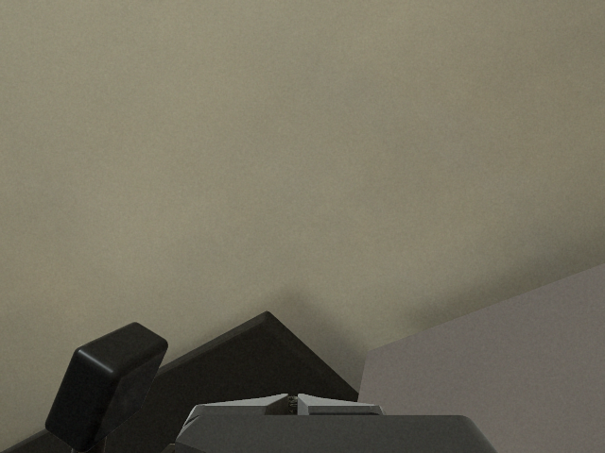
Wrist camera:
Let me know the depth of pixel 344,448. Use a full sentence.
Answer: From where the picture was taken, pixel 344,448 is about 97 millimetres away.
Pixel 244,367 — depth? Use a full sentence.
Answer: In camera coordinates, pixel 244,367 has a depth of 697 millimetres.
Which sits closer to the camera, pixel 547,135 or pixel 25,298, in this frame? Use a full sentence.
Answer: For pixel 547,135 versus pixel 25,298, closer to the camera is pixel 547,135.
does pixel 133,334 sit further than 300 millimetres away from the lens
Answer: Nope
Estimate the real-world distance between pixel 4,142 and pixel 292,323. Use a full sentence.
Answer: The segment joining pixel 4,142 and pixel 292,323 has a length of 520 millimetres.
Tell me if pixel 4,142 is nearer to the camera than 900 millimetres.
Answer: Yep
